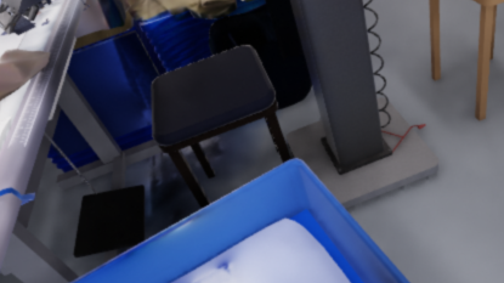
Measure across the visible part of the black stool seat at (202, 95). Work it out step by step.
Real span ≈ 34.3 cm
Edge pixels: (151, 115), (265, 72)
Span in the image = √((265 − 151)² + (115 − 72)²) = 122 px
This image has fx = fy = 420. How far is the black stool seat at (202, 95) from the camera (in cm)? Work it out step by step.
Depth = focal length × real span / span in the image = 420 × 34.3 / 122 = 118.1 cm
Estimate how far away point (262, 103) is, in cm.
110.2
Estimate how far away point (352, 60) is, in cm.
115.9
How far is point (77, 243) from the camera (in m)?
1.379
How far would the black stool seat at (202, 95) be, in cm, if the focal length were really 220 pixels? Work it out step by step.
Depth = focal length × real span / span in the image = 220 × 34.3 / 122 = 61.9 cm
